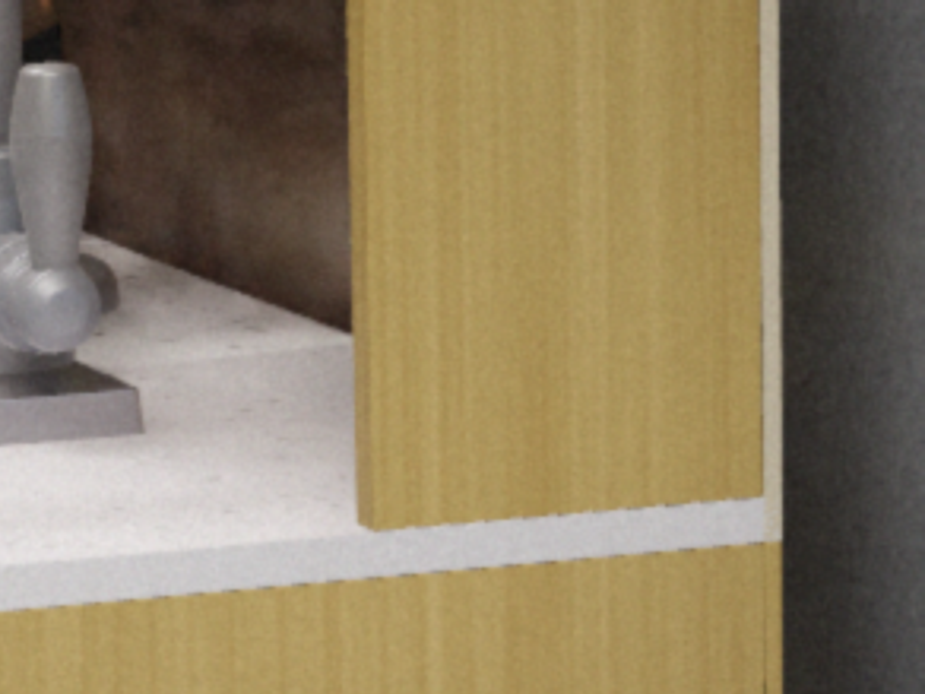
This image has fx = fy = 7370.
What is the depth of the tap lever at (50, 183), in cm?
193.2
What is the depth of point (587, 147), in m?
1.818
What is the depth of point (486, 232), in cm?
181.4
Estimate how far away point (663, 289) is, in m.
1.831
